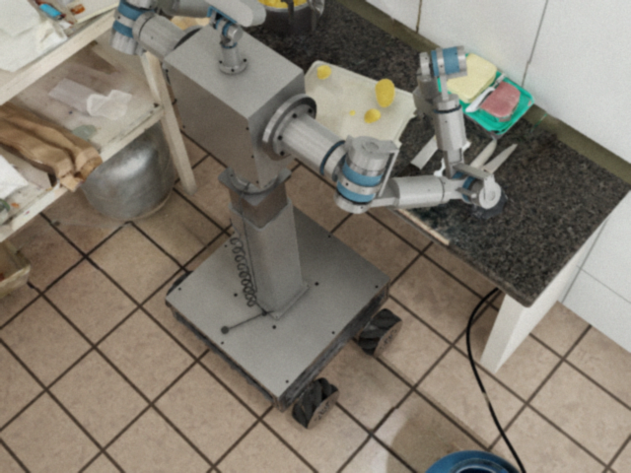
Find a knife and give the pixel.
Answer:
[479,163]

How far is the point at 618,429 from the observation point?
2762 mm

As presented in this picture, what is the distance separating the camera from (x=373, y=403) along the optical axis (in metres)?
2.85

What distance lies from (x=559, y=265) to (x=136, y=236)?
6.007 feet

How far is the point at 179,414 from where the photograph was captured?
2.85 metres

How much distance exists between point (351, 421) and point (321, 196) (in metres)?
0.98

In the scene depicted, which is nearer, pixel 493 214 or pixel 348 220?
pixel 493 214

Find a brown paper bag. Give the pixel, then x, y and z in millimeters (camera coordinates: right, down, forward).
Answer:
(34, 135), at (-969, -348, 2673)

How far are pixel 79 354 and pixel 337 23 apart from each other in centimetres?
157.9

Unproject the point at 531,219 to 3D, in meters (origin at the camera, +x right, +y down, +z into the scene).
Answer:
(0.598, -0.048, 2.146)

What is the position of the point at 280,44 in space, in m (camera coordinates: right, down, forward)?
(-0.113, -0.620, 2.513)

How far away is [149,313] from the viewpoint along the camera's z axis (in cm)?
306.6

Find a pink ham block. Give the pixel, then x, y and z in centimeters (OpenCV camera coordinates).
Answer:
[500, 104], at (53.7, -38.2, 225.6)

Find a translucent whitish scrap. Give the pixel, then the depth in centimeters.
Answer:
[116,105], 279.4 centimeters

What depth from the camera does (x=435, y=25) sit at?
2430 millimetres

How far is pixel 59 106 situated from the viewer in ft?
9.30

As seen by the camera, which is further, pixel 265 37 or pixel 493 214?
pixel 265 37

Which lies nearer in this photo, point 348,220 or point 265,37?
point 265,37

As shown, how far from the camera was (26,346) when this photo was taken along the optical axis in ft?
9.90

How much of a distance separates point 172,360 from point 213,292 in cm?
40.0

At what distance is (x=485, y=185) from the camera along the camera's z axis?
1.80m
